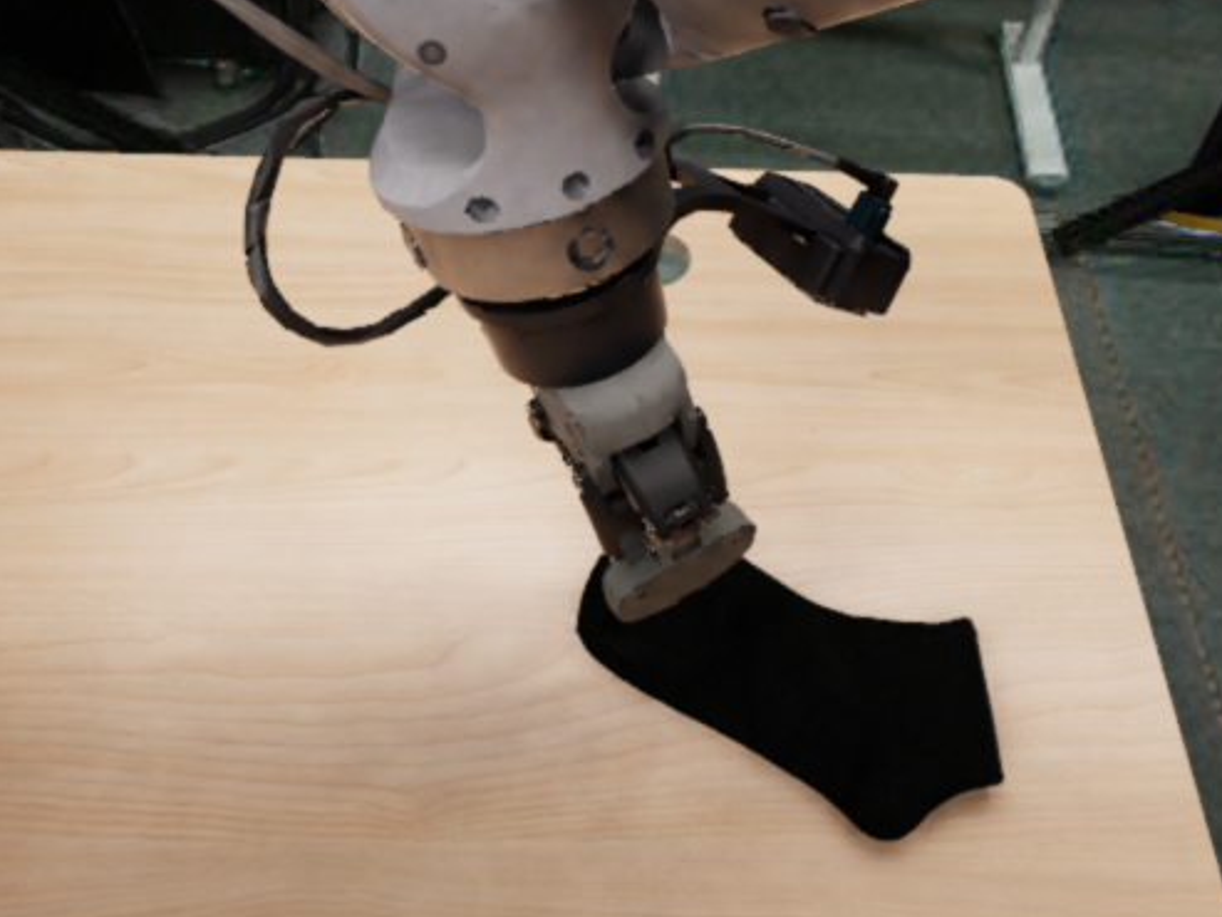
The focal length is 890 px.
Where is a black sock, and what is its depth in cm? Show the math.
Pixel: (742, 650)
Edges: (577, 634), (998, 749)
Size in the image = sqrt((998 - 577)^2 + (749 - 634)^2) = 436 px
True size ≈ 18.9 cm
Distance = focal length * true size / size in the image = 890 * 18.9 / 436 = 38.6 cm
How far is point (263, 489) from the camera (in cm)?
44.5
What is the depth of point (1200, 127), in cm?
170.9
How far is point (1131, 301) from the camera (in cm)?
143.7
